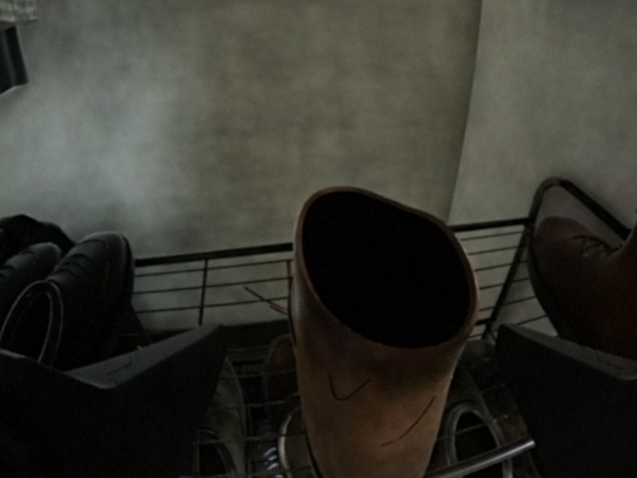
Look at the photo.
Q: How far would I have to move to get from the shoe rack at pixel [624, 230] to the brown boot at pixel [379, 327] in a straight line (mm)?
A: 293 millimetres
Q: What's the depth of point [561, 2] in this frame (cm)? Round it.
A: 33 centimetres
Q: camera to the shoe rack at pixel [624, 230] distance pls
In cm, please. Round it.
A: 30 centimetres
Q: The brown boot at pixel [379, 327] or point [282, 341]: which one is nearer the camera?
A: the brown boot at pixel [379, 327]
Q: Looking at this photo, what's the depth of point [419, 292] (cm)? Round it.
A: 17 centimetres
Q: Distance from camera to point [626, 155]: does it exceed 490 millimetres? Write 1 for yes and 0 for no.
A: 0
